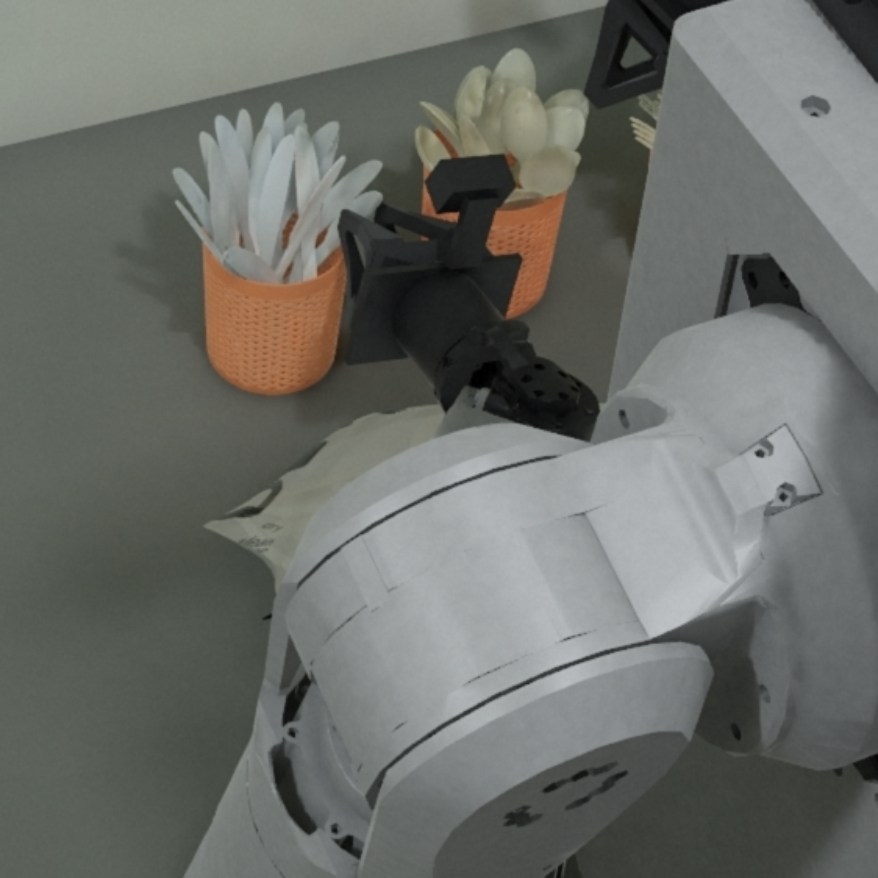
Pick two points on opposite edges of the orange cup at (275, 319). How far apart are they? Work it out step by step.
Actual size ~ 8.4 cm
Endpoints: (206, 318), (340, 321)
Apparent size = sqrt((340 - 206)**2 + (321 - 318)**2) = 134 px
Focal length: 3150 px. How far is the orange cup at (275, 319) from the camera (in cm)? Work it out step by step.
Depth = focal length * actual size / apparent size = 3150 * 8.4 / 134 = 197.5 cm
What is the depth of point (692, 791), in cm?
123.7
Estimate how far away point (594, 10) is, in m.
2.236
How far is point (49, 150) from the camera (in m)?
2.141
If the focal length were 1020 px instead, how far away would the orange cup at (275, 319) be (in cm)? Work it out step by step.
Depth = focal length * actual size / apparent size = 1020 * 8.4 / 134 = 63.9 cm
